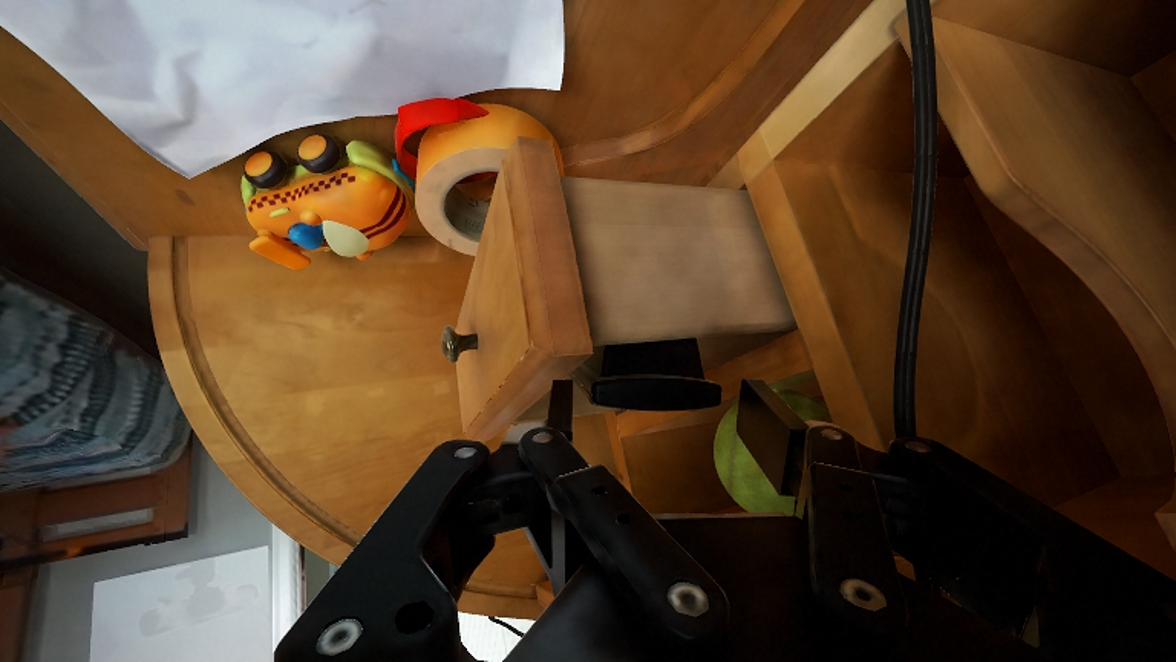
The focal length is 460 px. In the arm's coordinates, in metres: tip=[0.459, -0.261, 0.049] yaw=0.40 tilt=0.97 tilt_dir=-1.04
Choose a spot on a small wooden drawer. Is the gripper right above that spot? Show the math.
Small wooden drawer: pixel (599, 250)
Going straight down, the gripper lands at: (647, 375)
Gap right in the picture ≈ -0.008 m
Gap up in the picture ≈ 0.011 m
Picture right, in the arm's axes = (cos(yaw), sin(yaw)) = (cos(0.40), sin(0.40)) = (0.921, 0.389)
Picture up, in the arm's axes = (-sin(yaw), cos(yaw)) = (-0.389, 0.921)
Move = gap right * picture right + gap up * picture up = -0.008 * (0.921, 0.389) + 0.011 * (-0.389, 0.921) = (-0.012, 0.007) m
Goal = tip + move = (0.459, -0.261) + (-0.012, 0.007) = (0.447, -0.254) m
Distance to move = sqrt((-0.012)^2 + 0.007^2) = 0.014 m
Lined up (within 0.02 m)? 0.014 < 0.02, so yes
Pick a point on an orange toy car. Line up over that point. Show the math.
Orange toy car: pixel (339, 215)
Going straight down, the gripper lands at: (647, 375)
Gap right in the picture ≈ -0.166 m
Gap up in the picture ≈ -0.132 m (as if seen from straight overhead; perspective puts the point's pixel above the landing spot)
Picture right, in the arm's axes = (cos(yaw), sin(yaw)) = (cos(0.40), sin(0.40)) = (0.921, 0.389)
Picture up, in the arm's axes = (-sin(yaw), cos(yaw)) = (-0.389, 0.921)
Move = gap right * picture right + gap up * picture up = -0.166 * (0.921, 0.389) + (-0.132) * (-0.389, 0.921) = (-0.102, -0.186) m
Goal = tip + move = (0.459, -0.261) + (-0.102, -0.186) = (0.357, -0.447) m
Distance to move = sqrt((-0.102)^2 + (-0.186)^2) = 0.212 m
Lined up before moving (within 0.02 m)? 0.212 >= 0.02, so no
